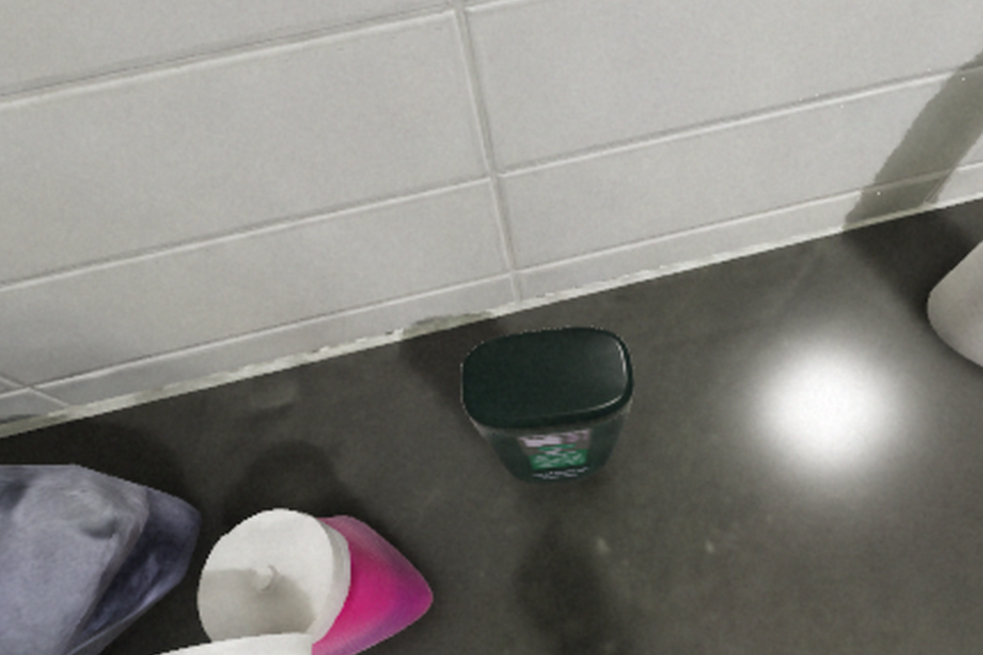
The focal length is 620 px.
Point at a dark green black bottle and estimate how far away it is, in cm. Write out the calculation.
Location: (546, 379)
Edge pixels: (462, 406), (630, 406)
Size in the image = 630 - 462 = 168 px
True size ≈ 4.4 cm
Depth = focal length · true size / size in the image = 620 · 4.4 / 168 = 16.2 cm
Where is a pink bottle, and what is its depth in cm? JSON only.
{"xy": [317, 589], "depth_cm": 17.7}
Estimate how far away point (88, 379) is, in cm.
28.7
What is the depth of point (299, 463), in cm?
28.9
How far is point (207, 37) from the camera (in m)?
0.158
